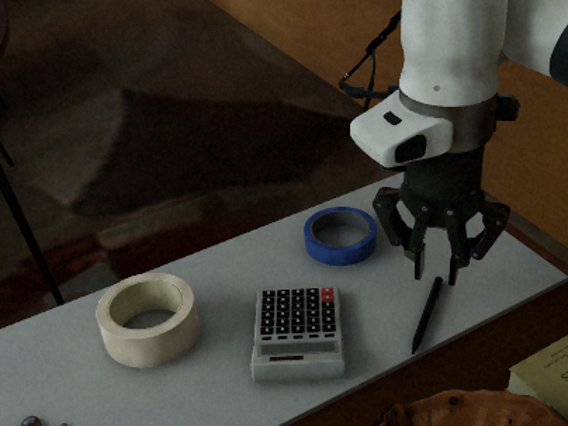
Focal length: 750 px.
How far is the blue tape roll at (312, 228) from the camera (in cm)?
92.5
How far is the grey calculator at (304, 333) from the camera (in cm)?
81.8
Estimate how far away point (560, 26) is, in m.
0.599
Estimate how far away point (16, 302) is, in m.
1.587
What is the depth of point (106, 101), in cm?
228.4
